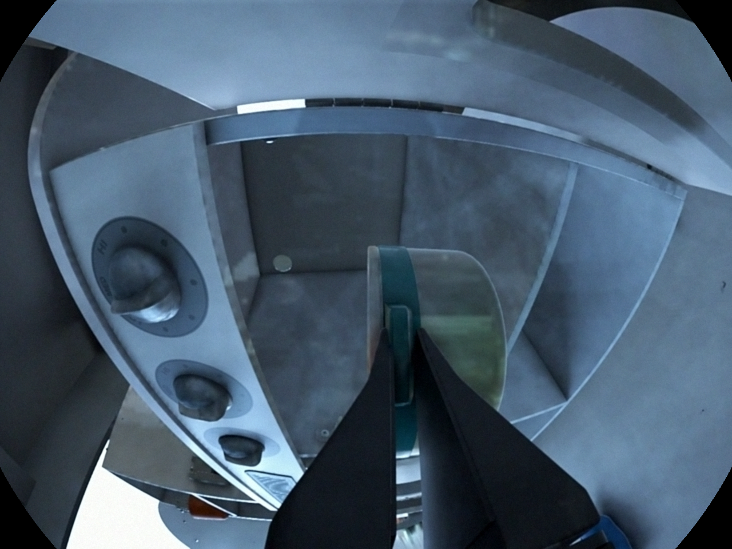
Estimate how far from the lens the spot at (254, 533) is. Use centimeters. Number only.
Answer:
47.1
Estimate how far from the lens the spot at (279, 132) is. Use centimeters. Number only.
Answer:
7.9
Estimate how far from the lens the spot at (183, 474) is. Use centimeters. Number only.
Answer:
34.2
Estimate how far from the lens the spot at (312, 357) is. Use centimeters. Number only.
Answer:
30.4
Estimate how far from the lens the spot at (258, 467) is. Use centimeters. Number only.
Answer:
20.6
